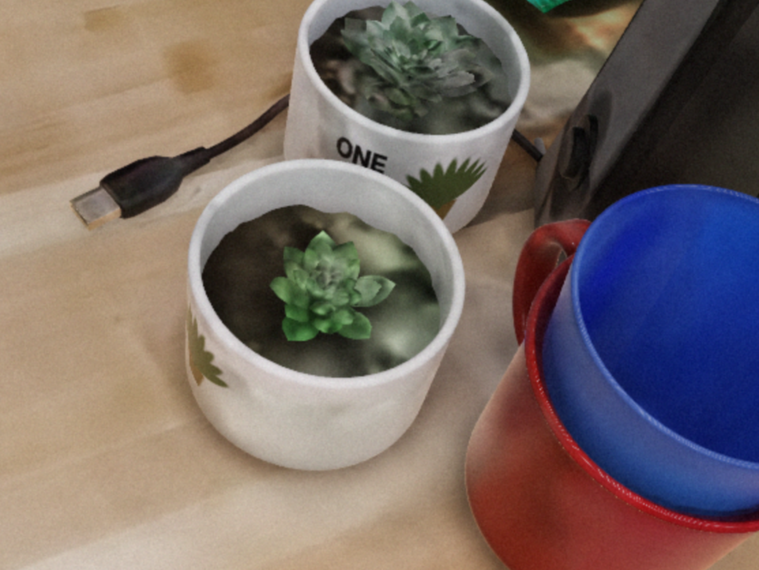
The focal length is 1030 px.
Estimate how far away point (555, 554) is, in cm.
28.6
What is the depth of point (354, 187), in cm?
31.8
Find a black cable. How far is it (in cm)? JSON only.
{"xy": [128, 191], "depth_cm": 35.2}
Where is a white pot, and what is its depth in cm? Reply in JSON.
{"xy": [365, 291], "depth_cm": 30.3}
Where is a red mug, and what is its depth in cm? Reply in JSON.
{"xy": [518, 453], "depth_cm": 27.7}
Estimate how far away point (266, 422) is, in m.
0.295
